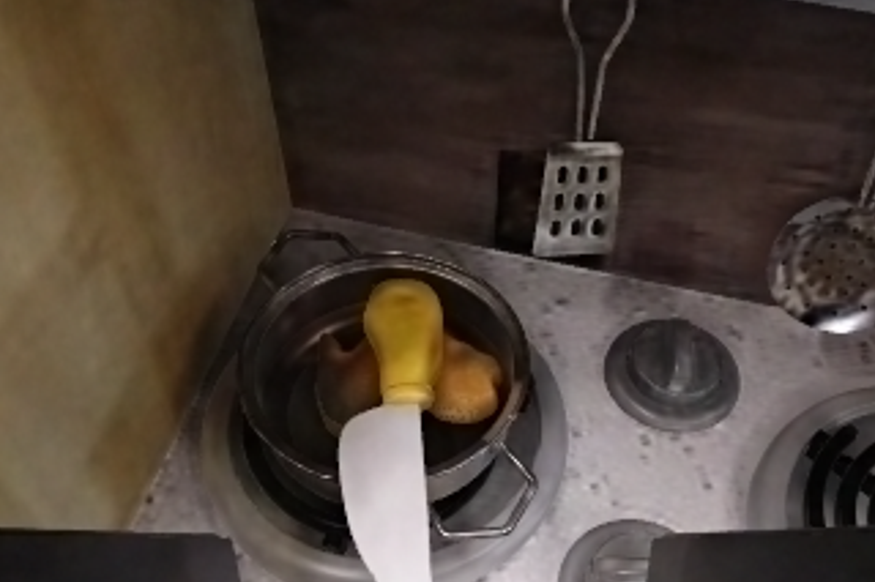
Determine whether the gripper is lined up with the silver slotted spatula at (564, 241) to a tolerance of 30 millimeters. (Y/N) N
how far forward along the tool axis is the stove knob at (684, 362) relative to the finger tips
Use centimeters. 20.3 centimeters
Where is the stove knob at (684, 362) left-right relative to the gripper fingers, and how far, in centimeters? right: 8.2 centimeters
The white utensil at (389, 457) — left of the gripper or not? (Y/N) Y
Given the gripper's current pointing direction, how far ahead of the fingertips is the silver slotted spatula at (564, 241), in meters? 0.236 meters
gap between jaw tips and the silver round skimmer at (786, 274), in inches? 10.3 inches
